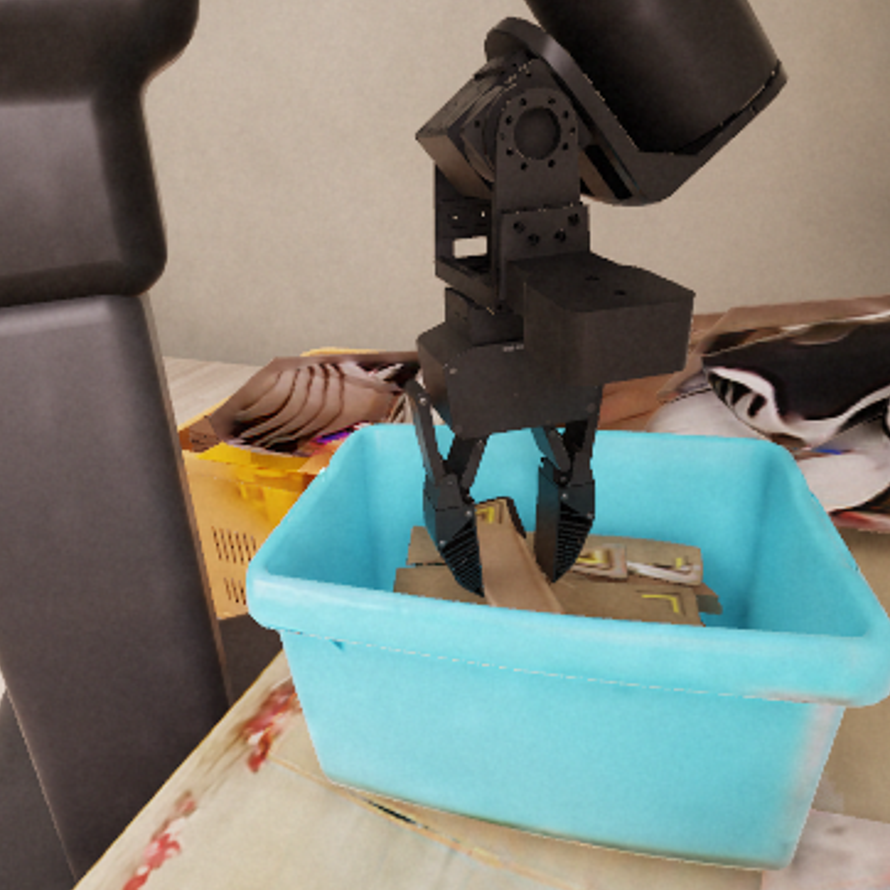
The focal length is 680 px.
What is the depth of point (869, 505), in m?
0.615
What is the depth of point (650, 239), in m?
2.105
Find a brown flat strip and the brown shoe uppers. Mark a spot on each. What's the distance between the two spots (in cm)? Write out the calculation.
Brown flat strip: at (679, 561), depth ≈ 46.4 cm
Brown shoe uppers: at (276, 399), depth ≈ 111.1 cm
Difference across the image ≈ 39.5 cm
Depth difference = 111.1 - 46.4 = 64.7 cm
Total distance = √(difference across the image² + depth difference²) = √(39.5² + 64.7²) = 75.8 cm
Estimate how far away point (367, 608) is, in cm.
33.4
